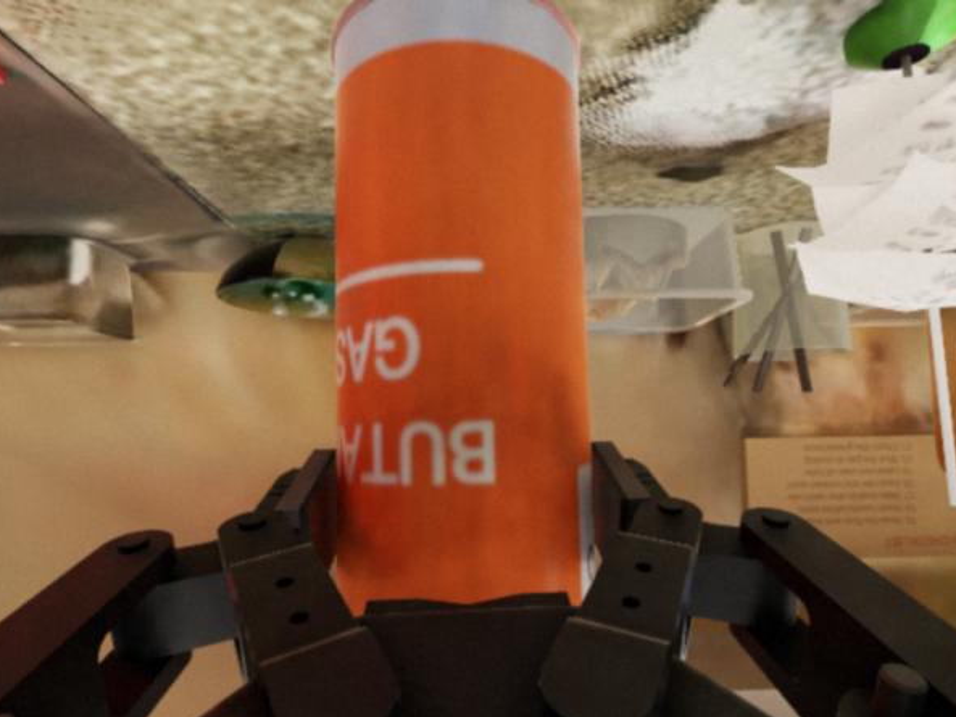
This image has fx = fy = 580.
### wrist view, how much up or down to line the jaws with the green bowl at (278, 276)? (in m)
up 0.033

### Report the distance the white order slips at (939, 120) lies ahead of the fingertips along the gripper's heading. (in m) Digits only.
0.058

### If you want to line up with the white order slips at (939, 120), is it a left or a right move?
right

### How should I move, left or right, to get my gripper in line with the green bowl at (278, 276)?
left

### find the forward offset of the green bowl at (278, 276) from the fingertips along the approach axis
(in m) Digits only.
0.282

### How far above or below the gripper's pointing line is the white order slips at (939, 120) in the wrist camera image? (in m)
up 0.101

